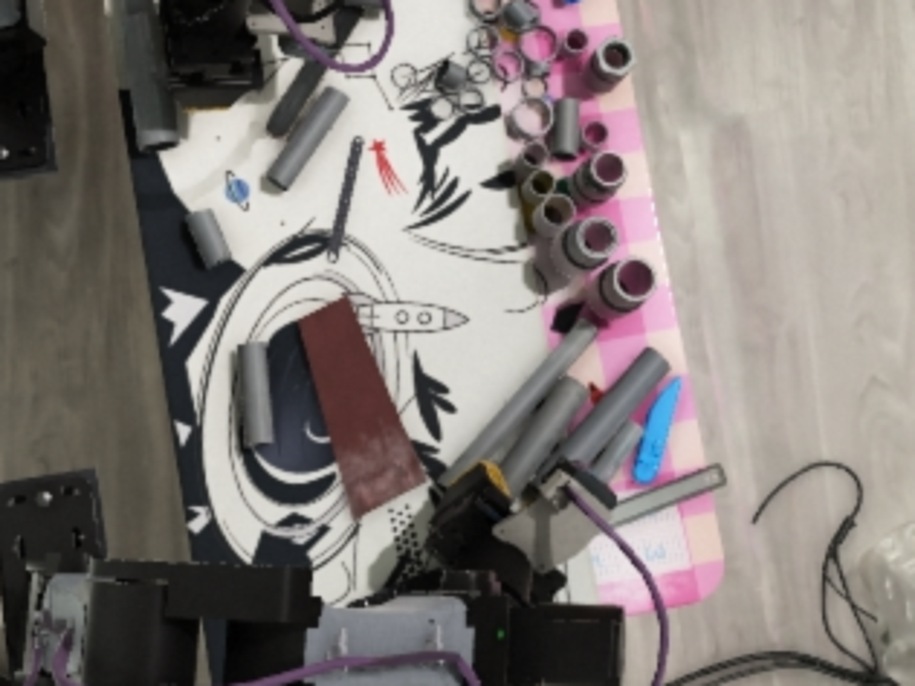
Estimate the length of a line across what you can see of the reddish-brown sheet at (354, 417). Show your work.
Physical size ≈ 15.6 cm
Edge pixels: (310, 314), (390, 500)
Size in the image = √((390 - 310)² + (500 - 314)²) = 202 px
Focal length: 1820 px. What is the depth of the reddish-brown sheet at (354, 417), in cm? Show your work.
Distance = focal length · physical size / size in the image = 1820 · 15.6 / 202 = 140.6 cm
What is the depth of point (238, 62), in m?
1.35
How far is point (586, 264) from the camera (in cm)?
142.0
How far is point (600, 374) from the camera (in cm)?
145.4
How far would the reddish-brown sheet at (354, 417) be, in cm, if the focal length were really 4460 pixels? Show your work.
Distance = focal length · physical size / size in the image = 4460 · 15.6 / 202 = 344.4 cm
